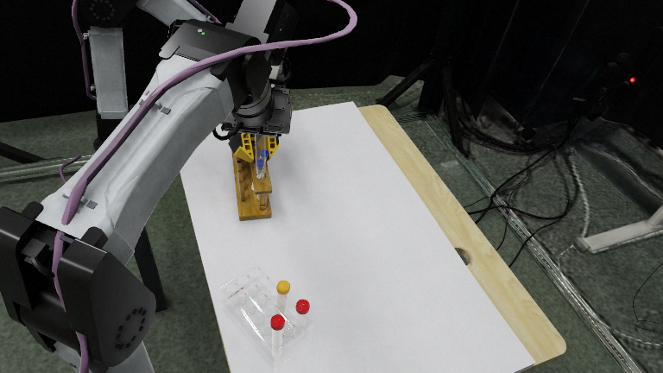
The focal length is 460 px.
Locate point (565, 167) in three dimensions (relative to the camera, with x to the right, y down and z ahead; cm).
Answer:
(109.6, -8.7, 213.8)

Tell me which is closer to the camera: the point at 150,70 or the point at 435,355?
the point at 435,355

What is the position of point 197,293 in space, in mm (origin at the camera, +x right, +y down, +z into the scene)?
(-438, 348, 1487)

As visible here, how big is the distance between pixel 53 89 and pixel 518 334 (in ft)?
5.872

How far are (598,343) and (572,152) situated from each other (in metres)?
1.037

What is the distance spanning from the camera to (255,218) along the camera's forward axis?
0.952m

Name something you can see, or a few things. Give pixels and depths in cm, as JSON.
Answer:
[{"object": "test tube", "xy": [260, 165], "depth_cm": 73.3}, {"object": "clear plastic tube rack", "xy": [244, 292], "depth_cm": 75.2}]

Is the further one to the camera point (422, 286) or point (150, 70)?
point (150, 70)

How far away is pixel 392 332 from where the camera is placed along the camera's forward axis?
80.8 centimetres

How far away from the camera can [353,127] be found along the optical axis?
1210mm

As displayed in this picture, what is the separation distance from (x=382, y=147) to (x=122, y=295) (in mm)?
894

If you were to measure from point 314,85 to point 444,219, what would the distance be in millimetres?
1256

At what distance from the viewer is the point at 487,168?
207.5cm

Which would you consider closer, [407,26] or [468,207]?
[468,207]

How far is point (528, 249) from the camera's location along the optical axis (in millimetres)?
1741

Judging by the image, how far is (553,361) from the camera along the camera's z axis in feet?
4.760

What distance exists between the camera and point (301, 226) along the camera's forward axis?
95.7 centimetres

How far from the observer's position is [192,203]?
97.1cm
